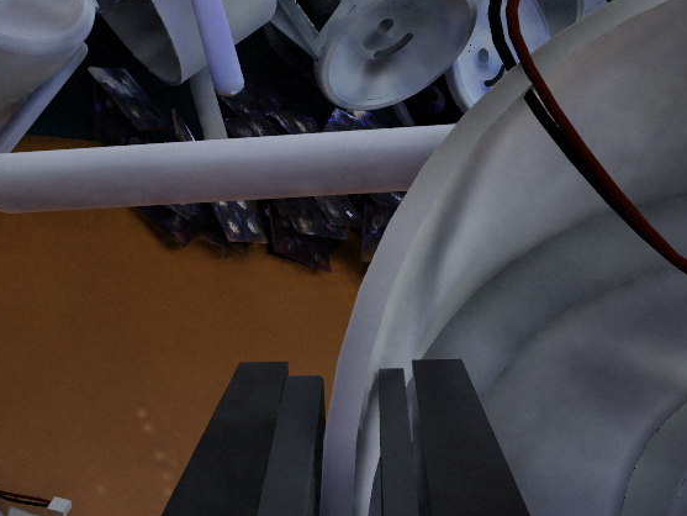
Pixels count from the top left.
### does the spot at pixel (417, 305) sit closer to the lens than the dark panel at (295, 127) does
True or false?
true

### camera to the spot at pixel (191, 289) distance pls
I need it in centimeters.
36.5 centimeters, roughly.

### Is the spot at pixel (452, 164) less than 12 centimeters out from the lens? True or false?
true

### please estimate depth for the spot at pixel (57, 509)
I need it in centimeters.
24.9 centimeters from the camera.

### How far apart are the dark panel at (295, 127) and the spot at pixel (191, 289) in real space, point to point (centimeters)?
13.5 centimeters

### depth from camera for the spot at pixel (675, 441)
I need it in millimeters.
It's roughly 94 millimeters from the lens.

